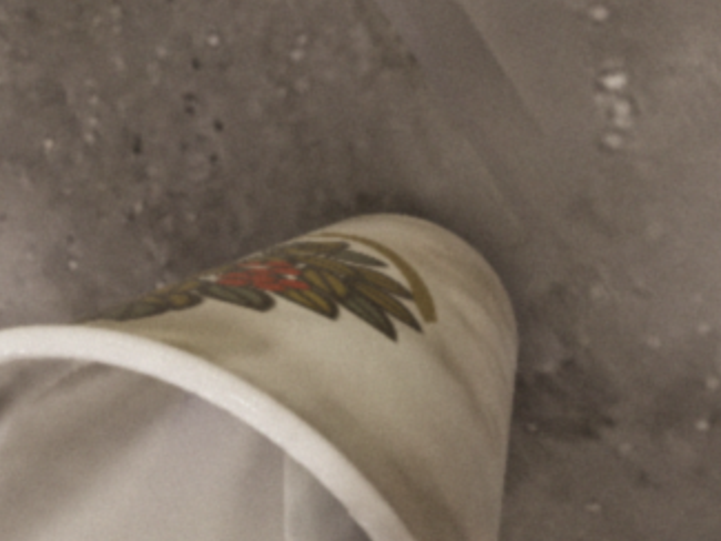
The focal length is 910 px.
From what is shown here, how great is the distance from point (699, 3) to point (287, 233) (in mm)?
109

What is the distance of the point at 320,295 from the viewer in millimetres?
139

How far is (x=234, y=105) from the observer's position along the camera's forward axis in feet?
0.791

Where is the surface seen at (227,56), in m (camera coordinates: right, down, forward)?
(-0.035, -0.056, 0.239)

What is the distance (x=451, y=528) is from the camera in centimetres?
11.0

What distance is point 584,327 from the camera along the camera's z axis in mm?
231

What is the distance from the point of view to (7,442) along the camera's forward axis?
5.24 inches

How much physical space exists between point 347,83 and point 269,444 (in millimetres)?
92

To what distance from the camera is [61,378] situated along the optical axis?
0.416 ft

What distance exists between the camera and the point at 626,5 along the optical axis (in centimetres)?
21.2

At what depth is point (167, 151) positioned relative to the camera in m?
0.249

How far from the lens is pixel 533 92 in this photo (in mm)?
222

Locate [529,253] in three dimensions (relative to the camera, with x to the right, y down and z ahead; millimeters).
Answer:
(40, -4, 231)

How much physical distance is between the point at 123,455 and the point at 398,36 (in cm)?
12.1

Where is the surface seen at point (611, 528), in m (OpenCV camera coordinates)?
(0.063, 0.066, 0.241)
